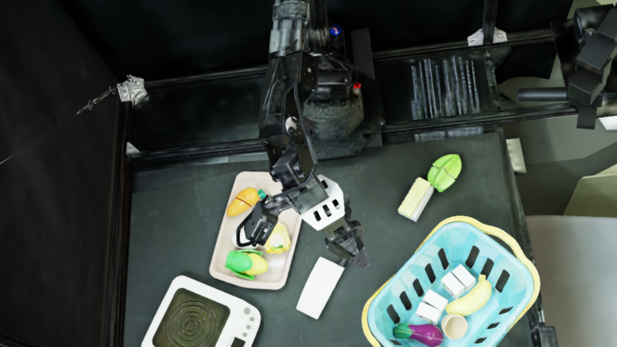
Query: Please compute the straight-line distance between the white block at pixel (434,299) and the toy food at pixel (234,211).
Options: 41 cm | 29 cm
Result: 41 cm
Query: does the toy food at pixel (234,211) sit further than 70 cm away from the lens
Options: Yes | No
Result: Yes
Query: What distance is the spot at (6,115) from the camera at?
Options: 103 cm | 72 cm
Result: 103 cm
Query: Where along the depth axis is the yellow toy banana at pixel (475,305), counting from the camera?
Options: 27 cm | 57 cm | 13 cm | 118 cm
Result: 118 cm
Query: How far is the spot at (202,307) from me, looking through this camera?
Options: 126 cm | 43 cm | 74 cm
Result: 126 cm
Query: Roughly how much farther back than the spot at (15,34) is the spot at (511,226)?
Options: 28 cm | 17 cm
Result: 17 cm
